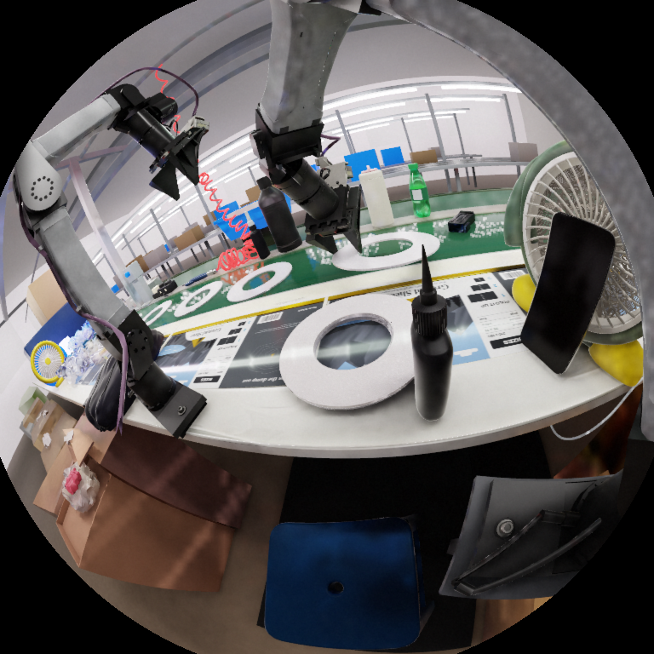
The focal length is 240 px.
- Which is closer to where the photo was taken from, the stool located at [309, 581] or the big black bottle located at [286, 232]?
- The stool.
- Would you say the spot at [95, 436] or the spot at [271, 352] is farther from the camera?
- The spot at [95, 436].
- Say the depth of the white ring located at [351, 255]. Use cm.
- Roughly 41.8 centimetres.
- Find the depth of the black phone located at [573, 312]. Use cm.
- Roughly 14.4 centimetres.
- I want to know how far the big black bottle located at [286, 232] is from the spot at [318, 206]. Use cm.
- Roughly 42.4 centimetres.
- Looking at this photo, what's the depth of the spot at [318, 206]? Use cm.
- Roughly 33.8 centimetres.
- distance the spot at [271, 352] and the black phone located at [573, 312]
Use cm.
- Roughly 39.0 centimetres.
